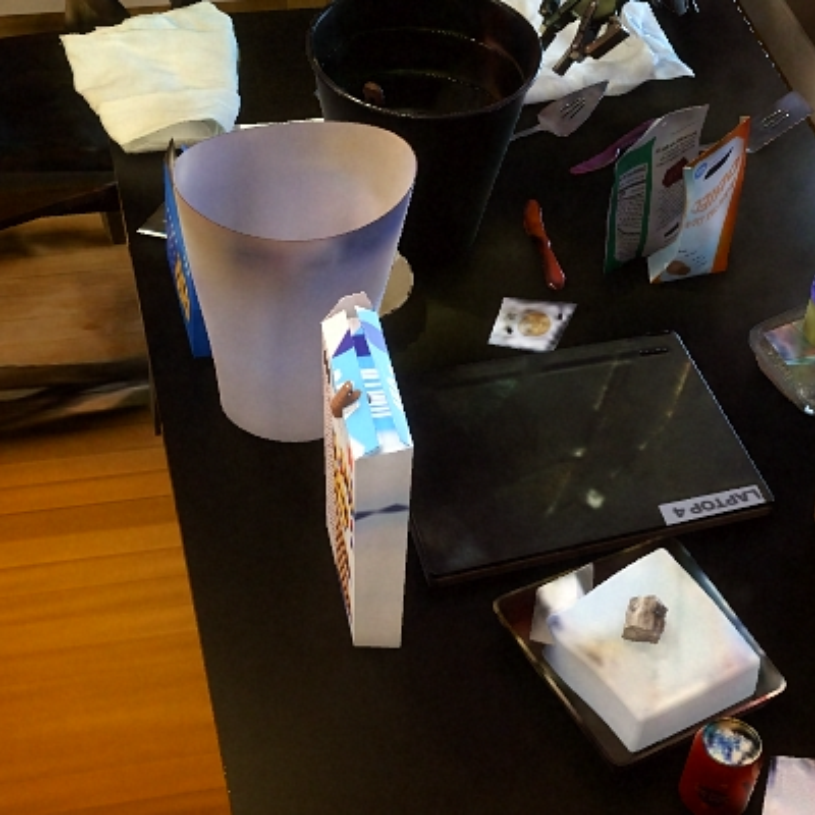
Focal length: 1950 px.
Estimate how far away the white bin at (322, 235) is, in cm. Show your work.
Physical size ≈ 20.8 cm
Edges: (198, 298), (393, 263)
Size in the image = √((393 - 198)² + (298 - 263)²) = 198 px
Depth = focal length × physical size / size in the image = 1950 × 20.8 / 198 = 204.8 cm
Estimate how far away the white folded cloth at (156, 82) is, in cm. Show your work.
Physical size ≈ 21.4 cm
Edges: (85, 99), (236, 65)
Size in the image = √((236 - 85)² + (99 - 65)²) = 155 px
Depth = focal length × physical size / size in the image = 1950 × 21.4 / 155 = 269.2 cm
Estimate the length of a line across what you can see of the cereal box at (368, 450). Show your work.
Physical size ≈ 35.8 cm
Edges: (364, 293), (373, 645)
Size in the image = √((373 - 364)² + (645 - 293)²) = 352 px
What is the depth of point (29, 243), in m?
3.55
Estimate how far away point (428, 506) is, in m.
2.09
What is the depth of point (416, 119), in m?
2.18
